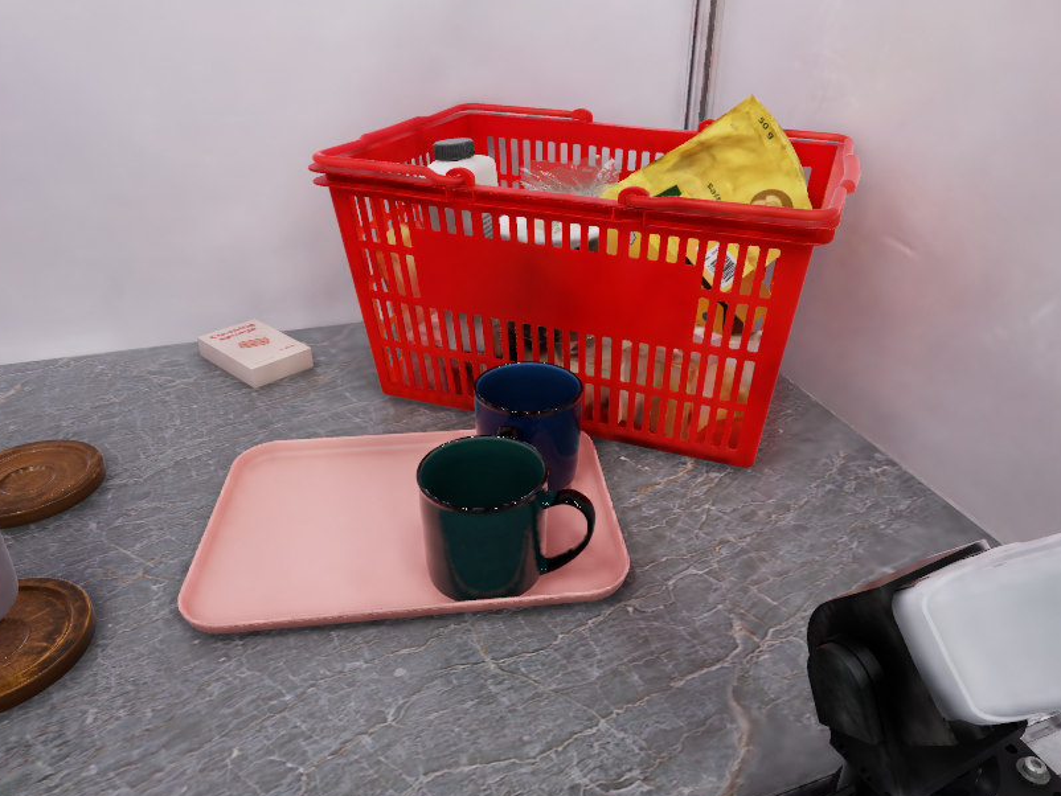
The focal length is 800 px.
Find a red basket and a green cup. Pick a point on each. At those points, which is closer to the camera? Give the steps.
Red basket: at (517, 284), depth ≈ 68.4 cm
Green cup: at (486, 524), depth ≈ 50.6 cm
Comparison: 50.6 < 68.4
Closer to the camera: green cup
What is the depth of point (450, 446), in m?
0.568
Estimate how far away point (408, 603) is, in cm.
54.4
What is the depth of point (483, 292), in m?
0.700
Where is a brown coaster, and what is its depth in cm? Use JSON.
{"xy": [62, 477], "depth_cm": 65.5}
